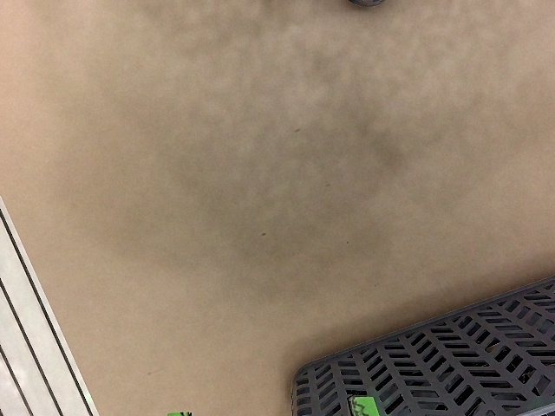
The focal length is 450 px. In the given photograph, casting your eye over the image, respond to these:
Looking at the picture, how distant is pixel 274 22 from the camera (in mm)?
303

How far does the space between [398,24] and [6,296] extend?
1.489ft

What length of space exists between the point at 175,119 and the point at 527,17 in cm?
25.0

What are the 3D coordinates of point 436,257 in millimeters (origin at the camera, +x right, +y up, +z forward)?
(116, -36, 331)

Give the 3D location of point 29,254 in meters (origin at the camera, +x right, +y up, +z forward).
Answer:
(-0.174, -0.033, 0.319)

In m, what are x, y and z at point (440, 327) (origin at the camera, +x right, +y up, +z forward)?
(0.114, -0.084, 0.318)

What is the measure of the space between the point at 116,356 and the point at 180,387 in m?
0.053

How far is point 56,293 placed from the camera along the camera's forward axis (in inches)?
12.74

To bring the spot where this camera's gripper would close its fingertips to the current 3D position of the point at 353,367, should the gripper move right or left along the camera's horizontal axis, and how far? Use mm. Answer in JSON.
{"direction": "right", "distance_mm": 52}

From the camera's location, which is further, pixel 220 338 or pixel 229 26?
pixel 220 338

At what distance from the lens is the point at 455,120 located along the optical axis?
1.040 feet

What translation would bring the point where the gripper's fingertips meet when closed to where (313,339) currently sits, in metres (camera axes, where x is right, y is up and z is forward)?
(0.028, -0.025, 0.184)

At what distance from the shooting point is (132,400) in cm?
33.7

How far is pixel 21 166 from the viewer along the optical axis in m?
0.310

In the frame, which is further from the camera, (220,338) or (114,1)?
(220,338)

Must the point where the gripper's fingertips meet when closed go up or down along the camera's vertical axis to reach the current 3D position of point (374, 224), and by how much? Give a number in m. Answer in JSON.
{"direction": "up", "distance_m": 0.061}

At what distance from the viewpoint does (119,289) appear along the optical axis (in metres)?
0.325

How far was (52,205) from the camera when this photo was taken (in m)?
0.315

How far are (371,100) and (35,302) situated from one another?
1.292 feet

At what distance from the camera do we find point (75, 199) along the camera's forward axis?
31.5 centimetres

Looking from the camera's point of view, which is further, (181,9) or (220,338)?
(220,338)

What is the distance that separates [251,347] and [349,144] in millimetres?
164

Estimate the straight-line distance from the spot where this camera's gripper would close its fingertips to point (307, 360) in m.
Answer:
0.192

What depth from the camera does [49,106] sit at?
30.5cm

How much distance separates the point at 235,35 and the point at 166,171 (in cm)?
10.3
